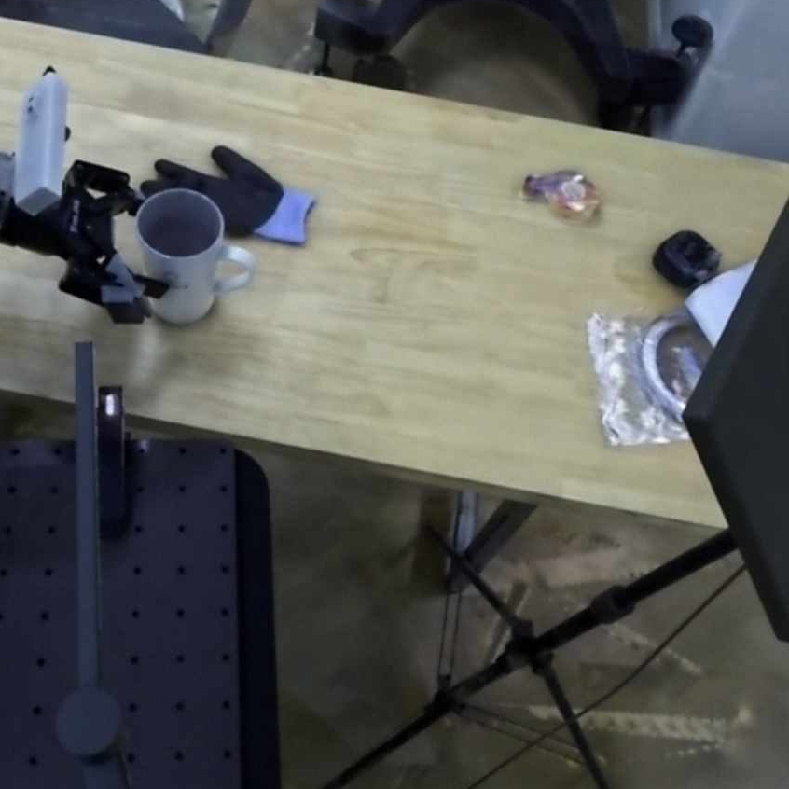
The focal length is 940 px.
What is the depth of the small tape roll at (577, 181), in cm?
110.3
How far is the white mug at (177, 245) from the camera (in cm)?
98.8
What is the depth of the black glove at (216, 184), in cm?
109.6
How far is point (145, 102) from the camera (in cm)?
114.5
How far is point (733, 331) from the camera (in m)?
0.517
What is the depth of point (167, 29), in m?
1.526
